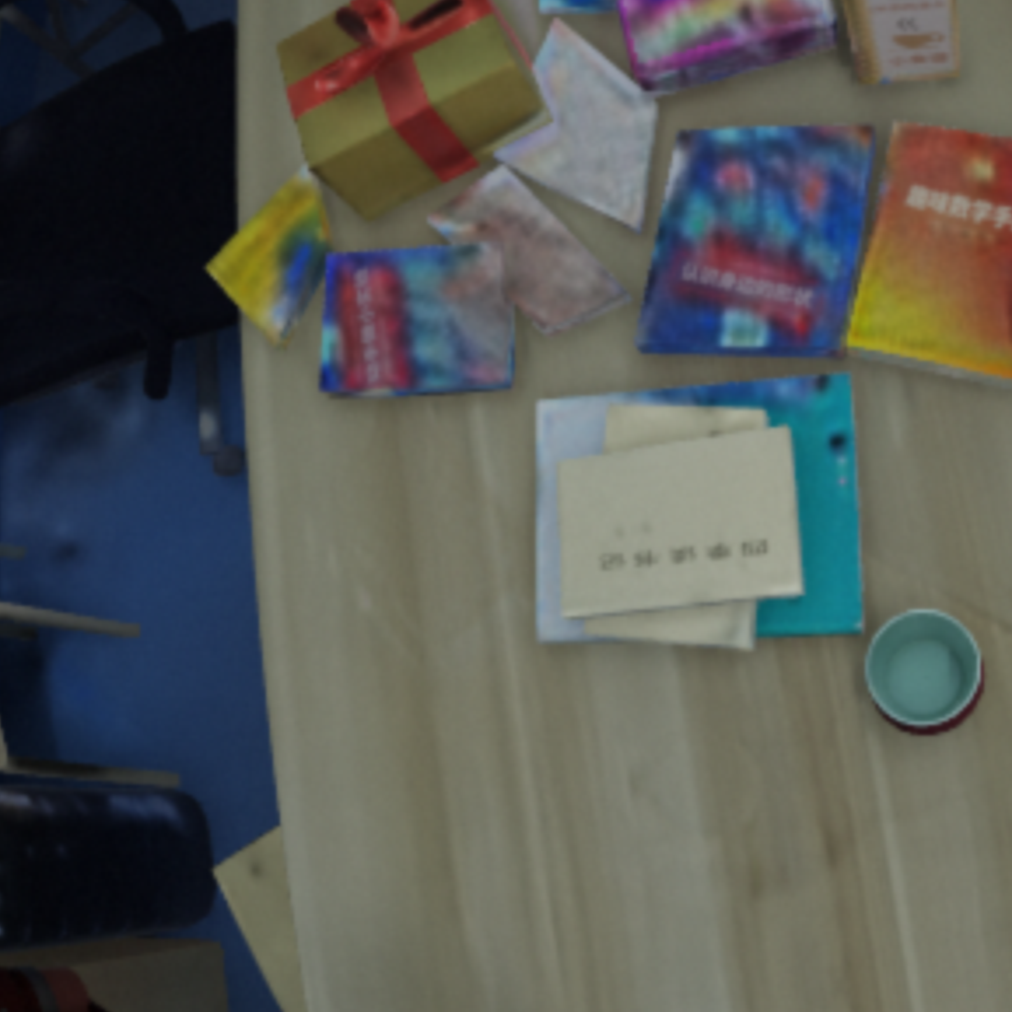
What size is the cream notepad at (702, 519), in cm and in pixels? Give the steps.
True span ~ 18.4 cm
Opposite edges: (560, 536), (797, 509)
Span in pixels = sqrt((797 - 560)**2 + (536 - 509)**2) = 239 px
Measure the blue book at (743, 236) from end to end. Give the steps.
True span ~ 17.3 cm
Opposite edges: (658, 224), (860, 253)
Span in pixels = sqrt((860 - 658)**2 + (253 - 224)**2) = 204 px
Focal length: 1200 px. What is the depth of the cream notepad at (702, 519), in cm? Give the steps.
Depth = focal length * true span / span in pixels = 1200 * 18.4 / 239 = 92.4 cm
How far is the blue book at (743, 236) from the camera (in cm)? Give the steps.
Depth = focal length * true span / span in pixels = 1200 * 17.3 / 204 = 101.8 cm
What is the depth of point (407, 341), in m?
1.03
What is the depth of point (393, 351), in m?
1.03
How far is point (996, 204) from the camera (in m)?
0.91
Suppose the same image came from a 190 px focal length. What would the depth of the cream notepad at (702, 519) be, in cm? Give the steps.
Depth = focal length * true span / span in pixels = 190 * 18.4 / 239 = 14.6 cm
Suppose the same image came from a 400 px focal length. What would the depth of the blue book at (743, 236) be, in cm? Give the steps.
Depth = focal length * true span / span in pixels = 400 * 17.3 / 204 = 33.9 cm
